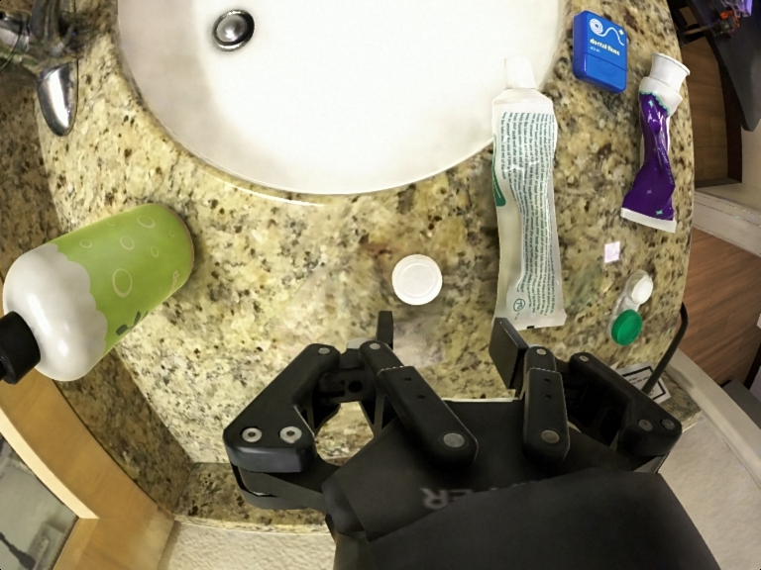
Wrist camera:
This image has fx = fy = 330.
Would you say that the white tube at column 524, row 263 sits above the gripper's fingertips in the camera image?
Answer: Yes
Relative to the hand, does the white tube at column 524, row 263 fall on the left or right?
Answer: Right
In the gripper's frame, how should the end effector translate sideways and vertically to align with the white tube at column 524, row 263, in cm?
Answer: 5.1 centimetres to the right, 3.1 centimetres up
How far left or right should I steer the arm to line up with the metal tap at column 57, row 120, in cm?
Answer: 28.2 centimetres to the left
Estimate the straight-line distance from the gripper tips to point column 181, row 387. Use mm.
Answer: 239 millimetres
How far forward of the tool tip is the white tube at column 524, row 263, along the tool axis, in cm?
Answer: 1.9 centimetres
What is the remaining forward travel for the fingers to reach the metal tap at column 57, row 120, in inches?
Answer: 0.3 inches
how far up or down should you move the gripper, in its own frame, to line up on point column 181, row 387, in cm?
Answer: 9.2 centimetres down
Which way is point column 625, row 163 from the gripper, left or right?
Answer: Right
